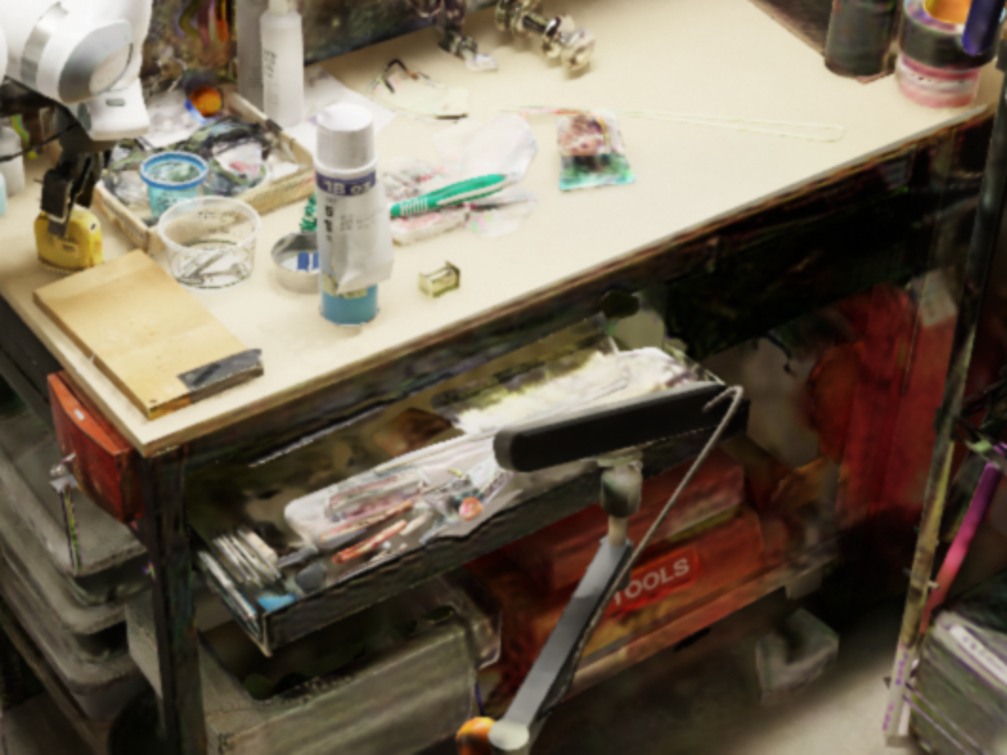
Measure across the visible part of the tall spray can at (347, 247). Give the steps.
Physical size ≈ 8.2 cm
Opposite edges: (318, 249), (392, 246)
Apparent size = √((392 − 318)² + (249 − 246)²) = 74 px
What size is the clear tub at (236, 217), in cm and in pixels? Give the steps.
Physical size ≈ 10.2 cm
Opposite edges: (165, 244), (256, 244)
Apparent size = 256 − 165 = 91 px
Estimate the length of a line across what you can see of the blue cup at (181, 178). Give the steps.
Physical size ≈ 7.3 cm
Opposite edges: (148, 188), (206, 171)
Apparent size = √((206 − 148)² + (188 − 171)²) = 60 px
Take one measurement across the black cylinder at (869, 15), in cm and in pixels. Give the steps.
Physical size ≈ 8.3 cm
Opposite edges: (832, 9), (894, 19)
Apparent size = √((894 − 832)² + (19 − 9)²) = 63 px
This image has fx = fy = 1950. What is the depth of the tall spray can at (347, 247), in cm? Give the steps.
Distance = focal length × physical size ÷ apparent size = 1950 × 8.2 ÷ 74 = 216.1 cm
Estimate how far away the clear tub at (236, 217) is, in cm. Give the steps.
Distance = focal length × physical size ÷ apparent size = 1950 × 10.2 ÷ 91 = 218.6 cm
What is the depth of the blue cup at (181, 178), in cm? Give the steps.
Distance = focal length × physical size ÷ apparent size = 1950 × 7.3 ÷ 60 = 237.2 cm
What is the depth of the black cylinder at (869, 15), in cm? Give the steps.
Distance = focal length × physical size ÷ apparent size = 1950 × 8.3 ÷ 63 = 256.9 cm
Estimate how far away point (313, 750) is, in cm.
238.0
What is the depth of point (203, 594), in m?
2.47
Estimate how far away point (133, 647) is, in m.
2.44
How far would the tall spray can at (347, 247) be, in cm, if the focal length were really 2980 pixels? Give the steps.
Distance = focal length × physical size ÷ apparent size = 2980 × 8.2 ÷ 74 = 330.2 cm
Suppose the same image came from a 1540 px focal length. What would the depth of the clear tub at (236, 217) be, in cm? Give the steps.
Distance = focal length × physical size ÷ apparent size = 1540 × 10.2 ÷ 91 = 172.6 cm
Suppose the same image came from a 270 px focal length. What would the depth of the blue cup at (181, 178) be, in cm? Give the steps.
Distance = focal length × physical size ÷ apparent size = 270 × 7.3 ÷ 60 = 32.9 cm
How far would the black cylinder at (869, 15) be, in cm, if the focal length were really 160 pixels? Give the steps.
Distance = focal length × physical size ÷ apparent size = 160 × 8.3 ÷ 63 = 21.1 cm
